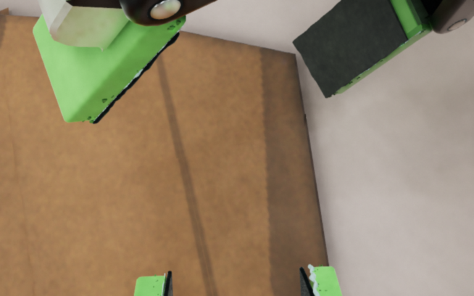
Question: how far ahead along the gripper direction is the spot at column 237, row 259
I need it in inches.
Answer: 1.9

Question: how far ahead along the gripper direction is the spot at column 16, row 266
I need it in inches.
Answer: 1.9

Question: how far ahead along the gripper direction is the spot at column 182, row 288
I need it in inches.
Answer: 1.7

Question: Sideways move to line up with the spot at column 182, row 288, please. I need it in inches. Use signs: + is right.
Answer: -0.7

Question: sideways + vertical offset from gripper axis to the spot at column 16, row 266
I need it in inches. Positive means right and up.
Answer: -3.0, -0.8

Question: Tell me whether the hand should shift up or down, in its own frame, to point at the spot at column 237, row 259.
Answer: down

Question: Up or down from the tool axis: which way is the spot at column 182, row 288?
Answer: down

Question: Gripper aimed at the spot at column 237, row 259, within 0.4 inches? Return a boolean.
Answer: False

